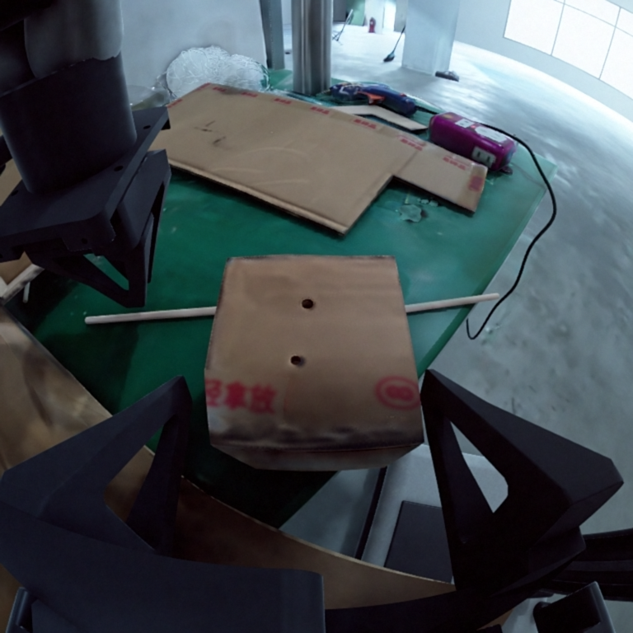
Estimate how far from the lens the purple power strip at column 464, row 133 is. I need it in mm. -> 310 mm
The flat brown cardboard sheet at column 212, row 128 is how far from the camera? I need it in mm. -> 328 mm
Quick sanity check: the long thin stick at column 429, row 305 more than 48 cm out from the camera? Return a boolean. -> False
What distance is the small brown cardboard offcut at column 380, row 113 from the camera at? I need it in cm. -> 38.7 cm
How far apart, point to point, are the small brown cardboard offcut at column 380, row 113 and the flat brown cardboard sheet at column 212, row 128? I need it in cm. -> 22.7 cm
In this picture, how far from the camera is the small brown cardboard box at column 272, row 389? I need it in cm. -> 10.1 cm
